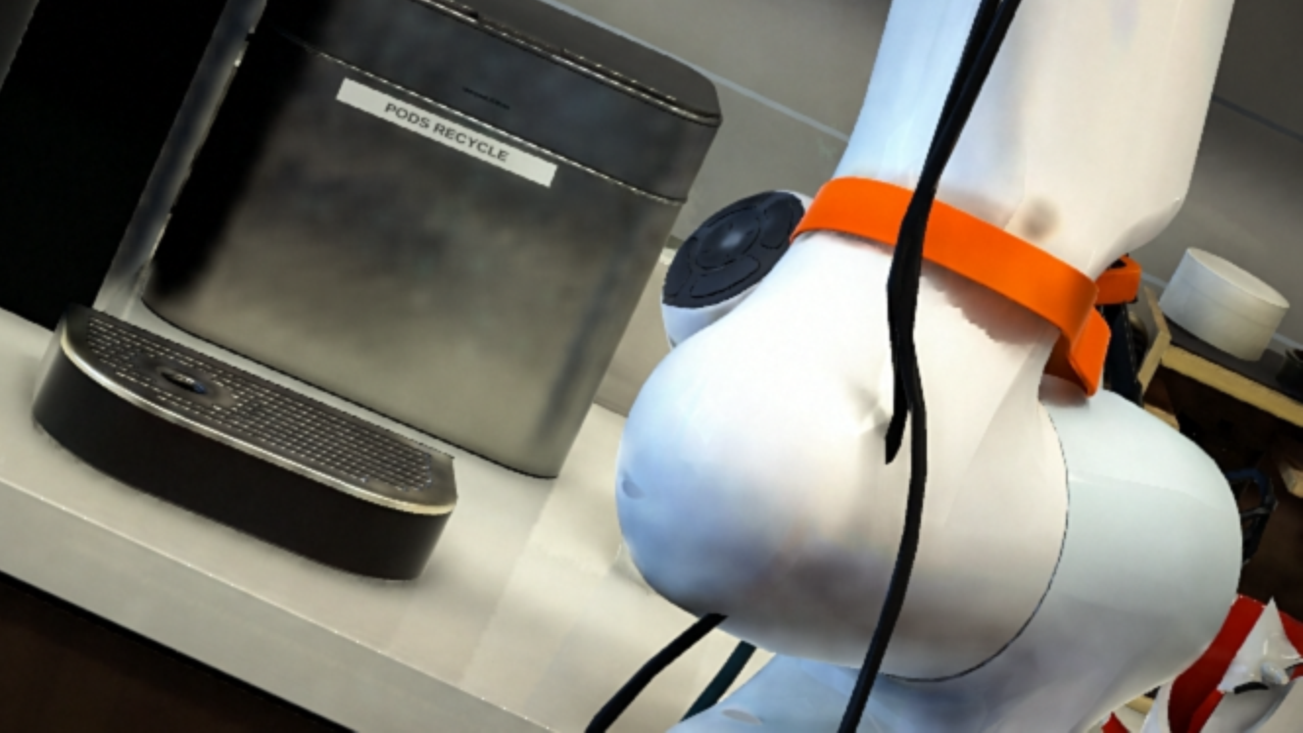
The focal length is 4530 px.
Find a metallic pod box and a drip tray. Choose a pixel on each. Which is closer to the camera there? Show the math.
Metallic pod box: at (449, 106), depth: about 234.5 cm
Drip tray: at (210, 422), depth: about 208.5 cm
Comparison: 208.5 < 234.5
Closer: drip tray
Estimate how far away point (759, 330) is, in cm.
143.4
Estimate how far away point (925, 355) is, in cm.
143.2
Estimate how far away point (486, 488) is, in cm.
234.7
